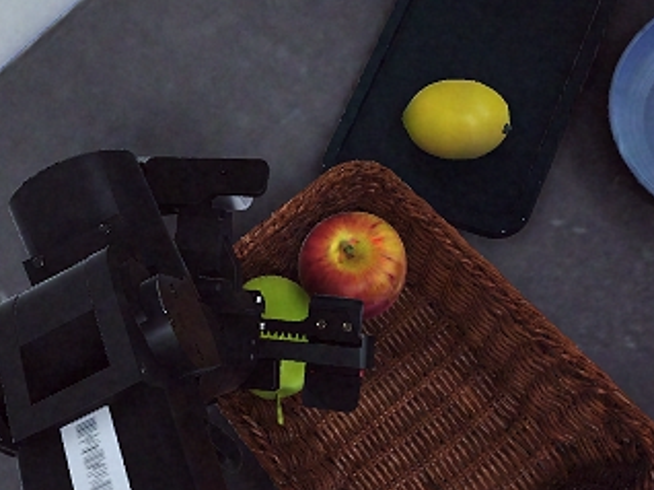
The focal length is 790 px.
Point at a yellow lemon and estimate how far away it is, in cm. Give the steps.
Position in the image: (476, 120)
Edge pixels: (403, 119), (510, 119)
Size in pixels = 510 − 403 = 107 px
Actual size ≈ 7.4 cm
Distance = focal length × actual size / size in pixels = 790 × 7.4 / 107 = 54.6 cm
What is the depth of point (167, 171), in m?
0.390
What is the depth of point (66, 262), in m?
0.314
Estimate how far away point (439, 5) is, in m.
0.649
